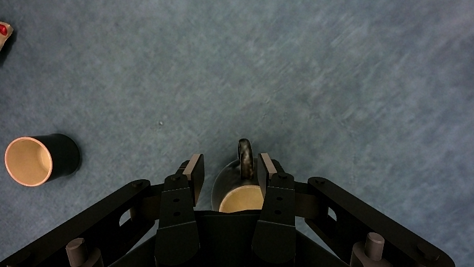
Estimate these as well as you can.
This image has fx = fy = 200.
> For alignment with the surface at (310, 3), how much vertical motion in the tool frame does the gripper need in mm? Use a full sentence.
The gripper's vertical error to the surface at (310, 3), expressed in its own frame, is 148 millimeters up.
> Compared with the jaws, is the small black cup on the left or the right? Use a full sentence.
In this image, the small black cup sits on the gripper's left.
> left/right distance from the fingertips to the surface at (351, 2)
Use mm. Use a full sentence.
To be in line with the surface at (351, 2), the fingertips should slide 133 millimeters right.
> need the TCP aimed at the surface at (351, 2), camera frame up or down? Use a full sentence.
Pointing the TCP at the surface at (351, 2) means moving it in the image up.
> The surface at (473, 159) sits on which side of the fingers, left or right? Use a full sentence.
Relative to the gripper, the surface at (473, 159) is on the right.
> How much more forward travel do the fingers need to be level with the surface at (351, 2) in mm? Use a full sentence.
The remaining forward travel before the fingers are even with the surface at (351, 2) is 108 millimeters.
